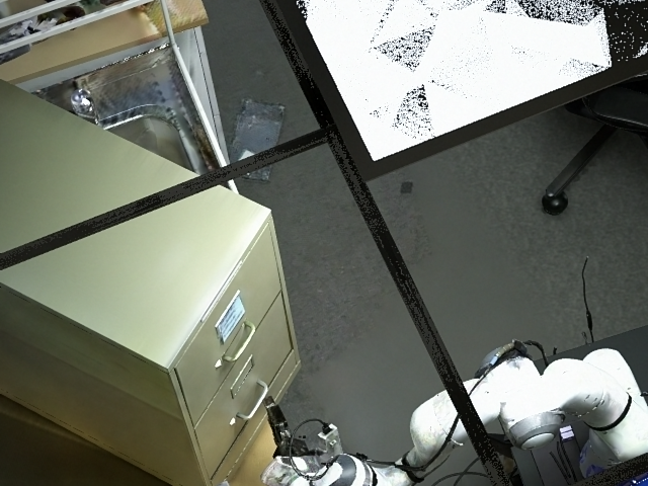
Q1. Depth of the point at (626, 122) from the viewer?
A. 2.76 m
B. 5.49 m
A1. B

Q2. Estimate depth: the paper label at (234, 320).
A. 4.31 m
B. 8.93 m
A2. A

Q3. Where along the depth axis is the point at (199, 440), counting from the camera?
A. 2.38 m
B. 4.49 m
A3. B

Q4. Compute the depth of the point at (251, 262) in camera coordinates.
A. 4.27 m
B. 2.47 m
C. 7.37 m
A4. A

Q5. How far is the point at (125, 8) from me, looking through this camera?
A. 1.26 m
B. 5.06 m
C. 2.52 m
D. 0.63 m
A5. B

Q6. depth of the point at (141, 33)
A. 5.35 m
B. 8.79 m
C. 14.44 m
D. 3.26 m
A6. A

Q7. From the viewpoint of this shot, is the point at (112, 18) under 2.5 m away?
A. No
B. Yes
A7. A

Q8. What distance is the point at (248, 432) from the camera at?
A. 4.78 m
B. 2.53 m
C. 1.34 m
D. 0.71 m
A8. A

